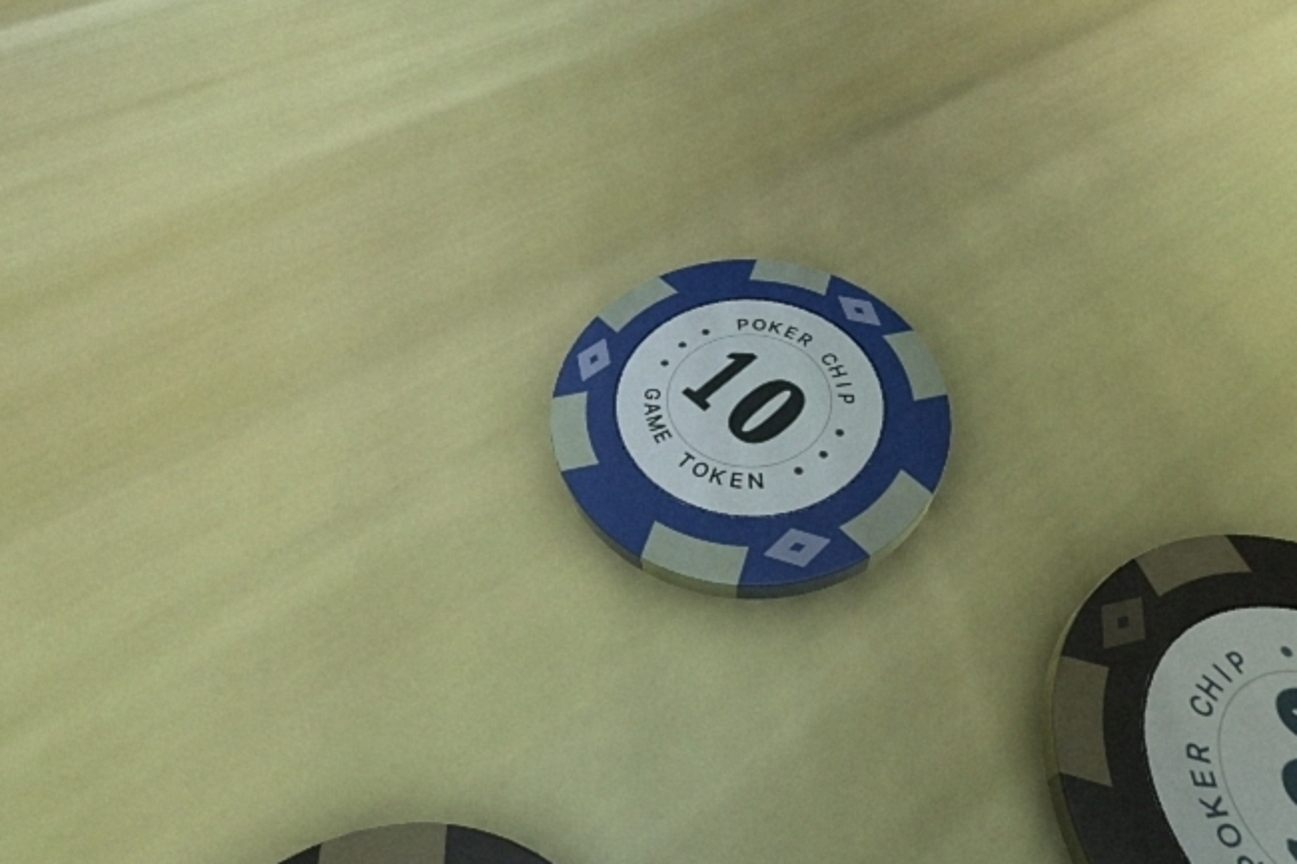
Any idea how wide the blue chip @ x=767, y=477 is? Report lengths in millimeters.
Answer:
39 millimetres wide.
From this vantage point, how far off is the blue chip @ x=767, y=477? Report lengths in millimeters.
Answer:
The camera is 75 millimetres from the blue chip @ x=767, y=477.
